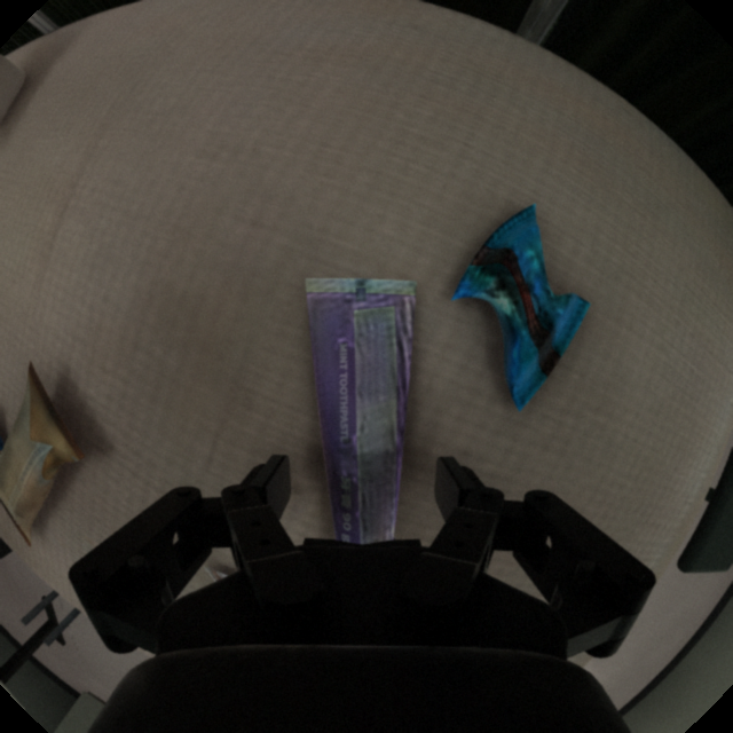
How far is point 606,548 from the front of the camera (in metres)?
0.06

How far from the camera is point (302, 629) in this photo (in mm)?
47

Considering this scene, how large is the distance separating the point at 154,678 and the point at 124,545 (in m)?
0.06

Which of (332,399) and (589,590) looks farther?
(332,399)

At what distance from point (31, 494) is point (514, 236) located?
0.35 metres

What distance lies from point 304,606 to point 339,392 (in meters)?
0.11

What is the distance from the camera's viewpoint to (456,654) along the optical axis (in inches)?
0.84

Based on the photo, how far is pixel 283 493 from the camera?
133 millimetres

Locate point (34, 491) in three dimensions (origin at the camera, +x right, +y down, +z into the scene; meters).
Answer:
(-0.237, 0.090, 0.142)

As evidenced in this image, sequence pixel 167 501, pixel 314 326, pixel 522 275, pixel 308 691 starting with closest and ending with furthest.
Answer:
pixel 308 691, pixel 167 501, pixel 522 275, pixel 314 326

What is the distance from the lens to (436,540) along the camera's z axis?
0.07 meters

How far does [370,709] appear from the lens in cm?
1.5

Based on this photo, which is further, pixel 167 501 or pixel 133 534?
pixel 167 501

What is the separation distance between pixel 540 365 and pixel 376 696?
0.16 m

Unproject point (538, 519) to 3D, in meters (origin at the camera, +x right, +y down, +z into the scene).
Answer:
(0.053, 0.047, 0.086)

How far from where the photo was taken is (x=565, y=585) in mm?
60

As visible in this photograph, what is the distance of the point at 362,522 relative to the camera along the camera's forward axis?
140 millimetres
